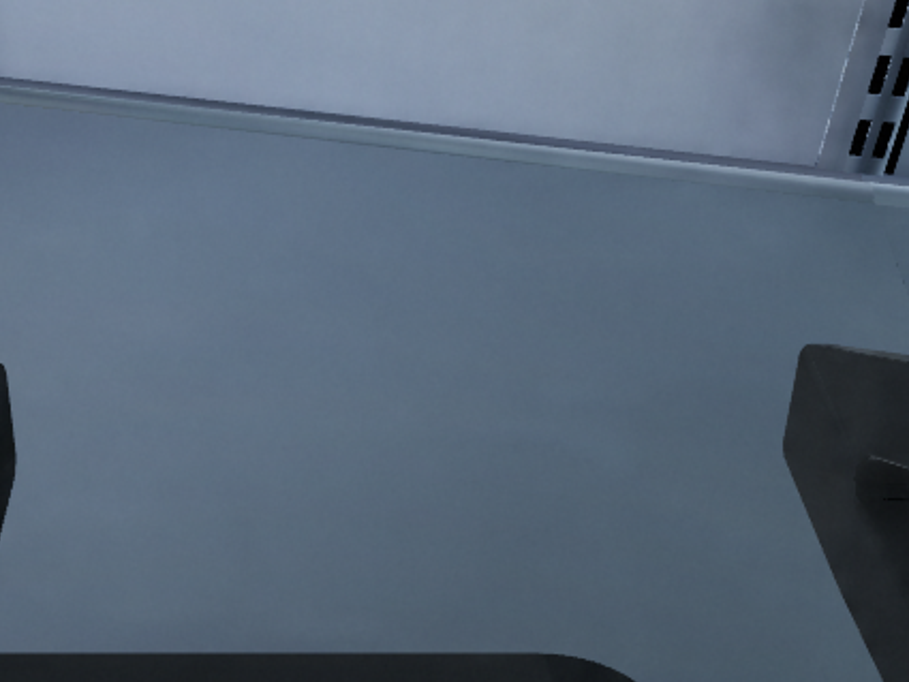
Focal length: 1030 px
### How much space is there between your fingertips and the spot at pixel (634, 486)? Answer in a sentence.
The distance from the fingertips to the spot at pixel (634, 486) is 154 millimeters.

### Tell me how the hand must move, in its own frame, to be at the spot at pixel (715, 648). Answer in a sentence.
Using the gripper's own axes, the move from the fingertips to the spot at pixel (715, 648) is 74 millimeters right, 95 millimeters down and 65 millimeters forward.

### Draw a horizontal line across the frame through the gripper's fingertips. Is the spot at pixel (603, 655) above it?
No.

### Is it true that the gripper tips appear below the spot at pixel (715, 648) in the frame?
No.

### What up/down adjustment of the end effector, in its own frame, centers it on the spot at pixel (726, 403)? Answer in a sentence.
In the end effector's frame, the vertical correction needed to align with the spot at pixel (726, 403) is 79 millimeters down.

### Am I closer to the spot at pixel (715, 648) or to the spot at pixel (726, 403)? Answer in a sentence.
Checking the spot at pixel (715, 648) against the spot at pixel (726, 403), the one nearer my gripper is the spot at pixel (715, 648).

